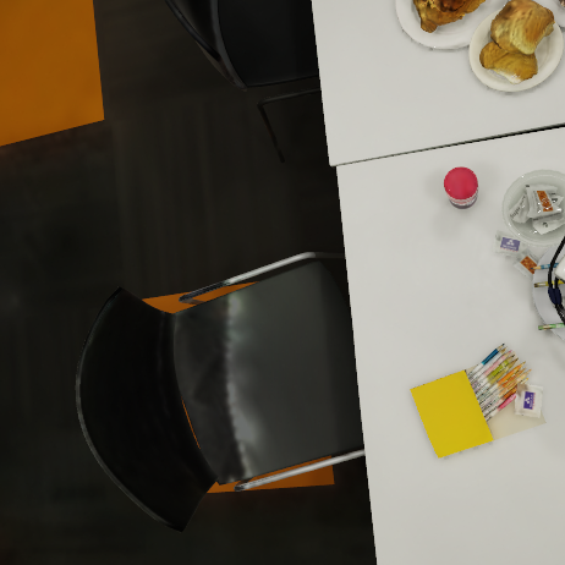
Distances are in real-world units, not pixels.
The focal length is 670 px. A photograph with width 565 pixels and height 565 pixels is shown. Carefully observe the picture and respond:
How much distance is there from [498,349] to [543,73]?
1.515ft

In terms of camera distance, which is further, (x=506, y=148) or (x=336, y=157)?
(x=336, y=157)

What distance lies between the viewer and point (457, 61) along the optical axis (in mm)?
1174

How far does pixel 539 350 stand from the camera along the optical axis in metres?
1.114

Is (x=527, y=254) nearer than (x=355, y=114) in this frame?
Yes

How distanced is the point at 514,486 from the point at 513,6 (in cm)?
77.8

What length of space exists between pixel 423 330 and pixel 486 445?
0.690 ft

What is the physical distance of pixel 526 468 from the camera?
1111mm

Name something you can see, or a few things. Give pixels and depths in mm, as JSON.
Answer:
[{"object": "clear round container", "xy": [533, 196], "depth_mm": 1048}, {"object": "sugar packet", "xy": [530, 394], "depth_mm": 1108}, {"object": "golden bread roll", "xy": [525, 29], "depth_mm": 1080}, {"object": "yellow pencil holder", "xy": [442, 411], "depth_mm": 1140}]

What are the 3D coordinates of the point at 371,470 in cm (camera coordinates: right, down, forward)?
(15.2, 32.2, 117.7)

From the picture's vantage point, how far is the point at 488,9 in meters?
1.160

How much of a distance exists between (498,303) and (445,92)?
37.7 centimetres

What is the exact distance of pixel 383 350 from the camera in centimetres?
118.3

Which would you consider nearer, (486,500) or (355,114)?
(486,500)

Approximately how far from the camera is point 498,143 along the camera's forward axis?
1149 millimetres

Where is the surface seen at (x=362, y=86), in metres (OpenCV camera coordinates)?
(0.146, -0.356, 1.218)

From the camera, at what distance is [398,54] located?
1204mm

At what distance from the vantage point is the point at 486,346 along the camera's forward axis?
1137mm
